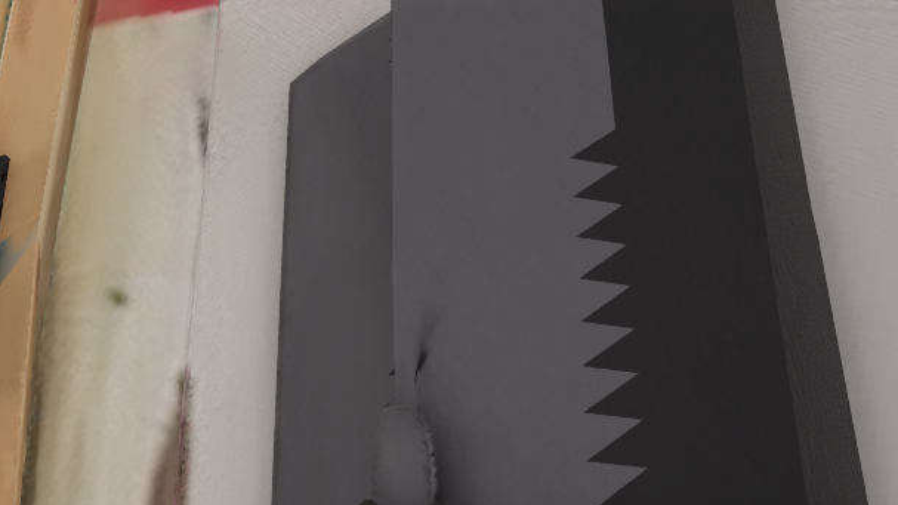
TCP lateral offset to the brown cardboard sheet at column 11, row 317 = 145 mm to the left
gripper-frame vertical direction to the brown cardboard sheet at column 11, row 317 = down
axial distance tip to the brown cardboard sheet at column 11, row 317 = 206 mm
